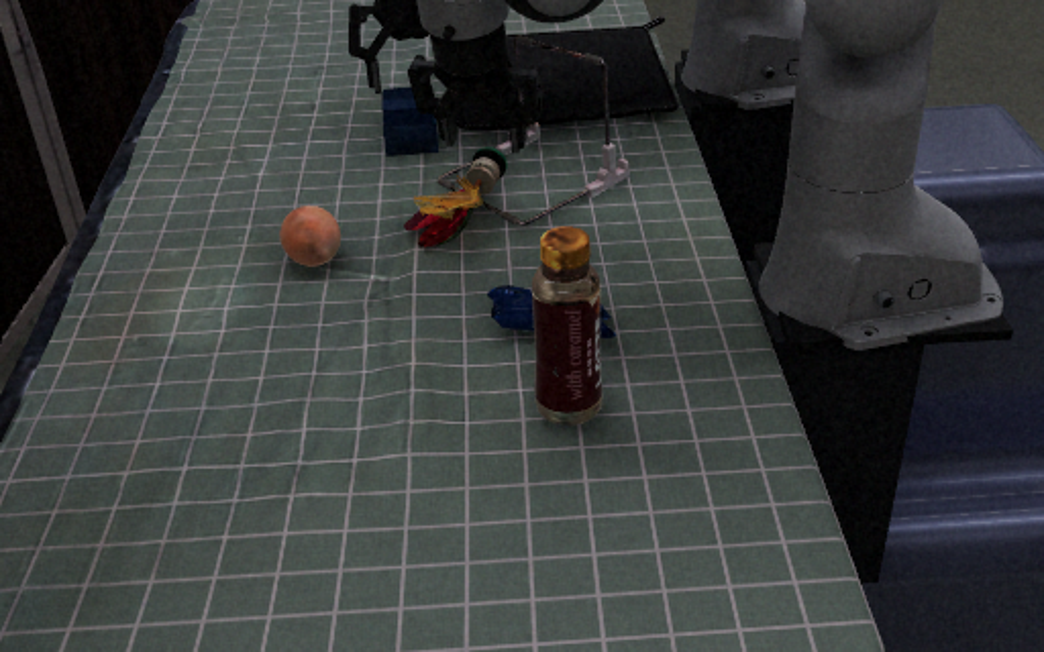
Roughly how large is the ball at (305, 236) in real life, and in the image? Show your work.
Actual size ~ 6.1 cm
Edge pixels: (279, 236), (340, 236)
Apparent size = 340 - 279 = 61 px
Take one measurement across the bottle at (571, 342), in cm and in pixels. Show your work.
Actual size ~ 5.3 cm
Edge pixels: (534, 344), (599, 342)
Apparent size = sqrt((599 - 534)**2 + (344 - 342)**2) = 65 px
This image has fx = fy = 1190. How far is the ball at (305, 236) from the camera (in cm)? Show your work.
Distance from the camera = focal length * actual size / apparent size = 1190 * 6.1 / 61 = 119.0 cm
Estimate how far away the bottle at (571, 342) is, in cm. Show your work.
Distance from the camera = focal length * actual size / apparent size = 1190 * 5.3 / 65 = 97.0 cm
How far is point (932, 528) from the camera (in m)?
1.36
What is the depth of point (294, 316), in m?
1.16
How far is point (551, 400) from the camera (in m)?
1.00
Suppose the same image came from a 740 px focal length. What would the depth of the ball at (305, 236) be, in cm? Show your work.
Distance from the camera = focal length * actual size / apparent size = 740 * 6.1 / 61 = 74.0 cm
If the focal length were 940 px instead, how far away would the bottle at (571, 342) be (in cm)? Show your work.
Distance from the camera = focal length * actual size / apparent size = 940 * 5.3 / 65 = 76.6 cm
